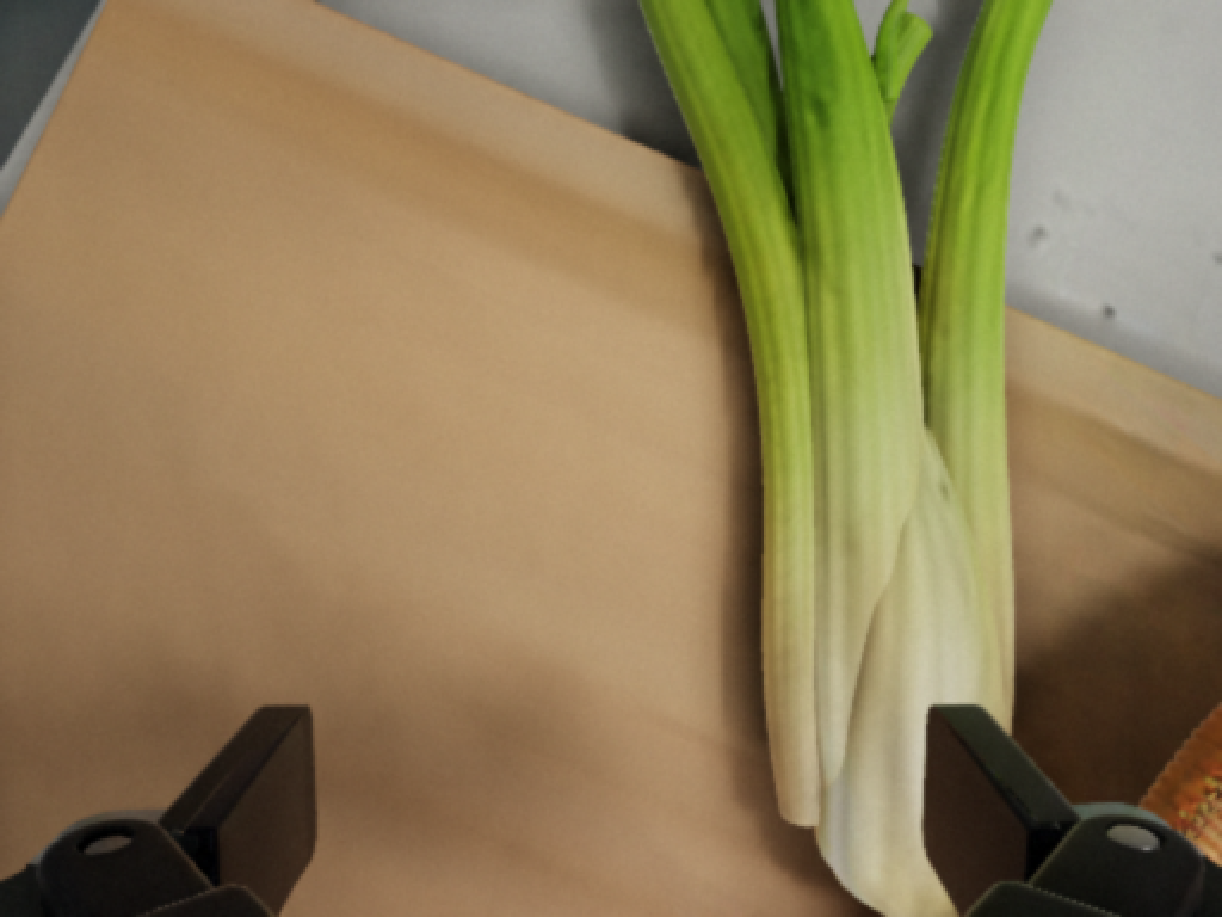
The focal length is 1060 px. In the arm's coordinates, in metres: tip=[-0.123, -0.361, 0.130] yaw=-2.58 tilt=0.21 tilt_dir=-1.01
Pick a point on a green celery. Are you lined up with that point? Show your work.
Green celery: pixel (884, 567)
Where the gripper would land: (613, 640)
Error right in the image ≈ 0.064 m
Error up in the image ≈ 0.021 m
Image right, in the arm's axes = (cos(yaw), sin(yaw)) = (cos(-2.58), sin(-2.58)) = (-0.846, -0.533)
Image up, in the arm's axes = (-sin(yaw), cos(yaw)) = (0.533, -0.846)
Move = error right × image right + error up × image up = 0.064 × (-0.846, -0.533) + 0.021 × (0.533, -0.846) = (-0.043, -0.052) m
Goal = tip + move = (-0.123, -0.361) + (-0.043, -0.052) = (-0.166, -0.413) m
Distance to move = √((-0.043)² + (-0.052)²) = 0.067 m
Lined up (within 0.02 m)? 0.067 ≥ 0.02, so no
